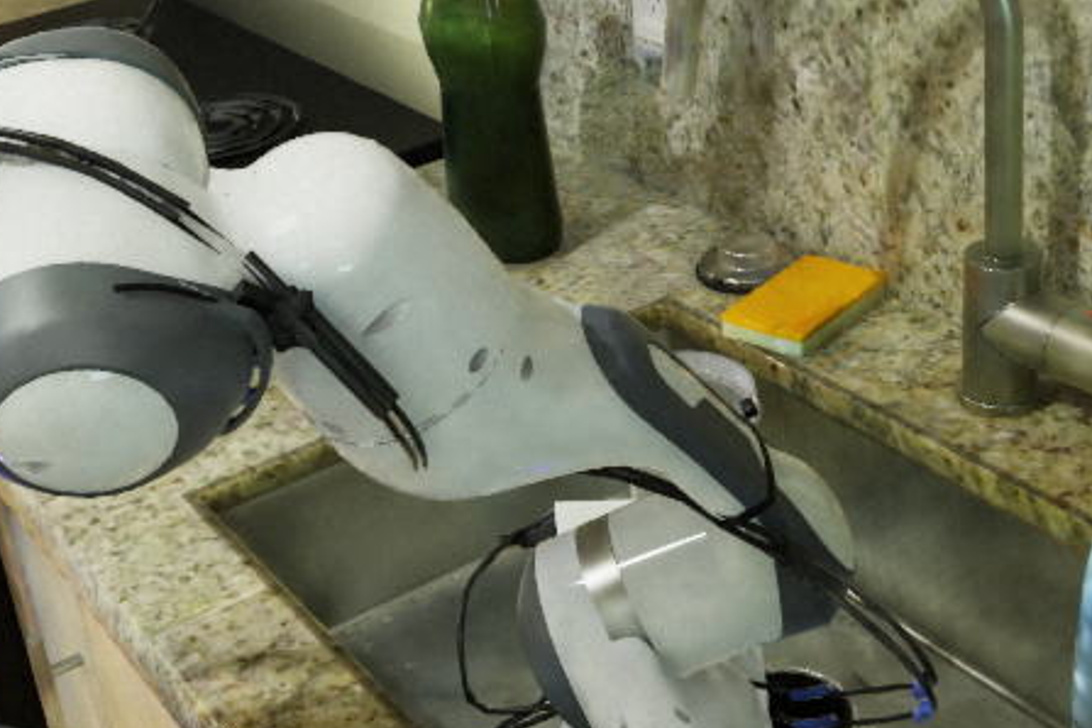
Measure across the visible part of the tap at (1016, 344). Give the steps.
Physical size ≈ 10.9 cm
Opposite edges: (1013, 417), (1022, 254)
Size in the image = √((1022 − 1013)² + (417 − 254)²) = 163 px
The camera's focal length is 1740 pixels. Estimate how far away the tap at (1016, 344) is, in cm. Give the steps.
Distance from the camera = focal length × physical size ÷ size in the image = 1740 × 10.9 ÷ 163 = 116.4 cm
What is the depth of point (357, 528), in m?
1.235
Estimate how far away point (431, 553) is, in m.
1.278
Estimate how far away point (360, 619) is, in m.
1.262
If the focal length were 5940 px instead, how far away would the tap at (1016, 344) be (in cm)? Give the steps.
Distance from the camera = focal length × physical size ÷ size in the image = 5940 × 10.9 ÷ 163 = 397.2 cm
